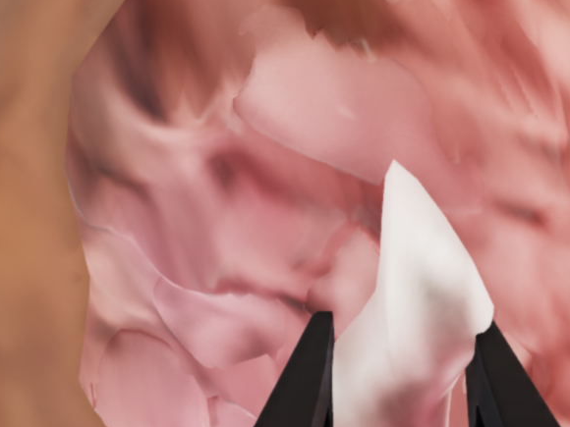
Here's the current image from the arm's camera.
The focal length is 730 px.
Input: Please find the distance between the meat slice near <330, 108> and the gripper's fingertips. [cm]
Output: 5.1 centimetres
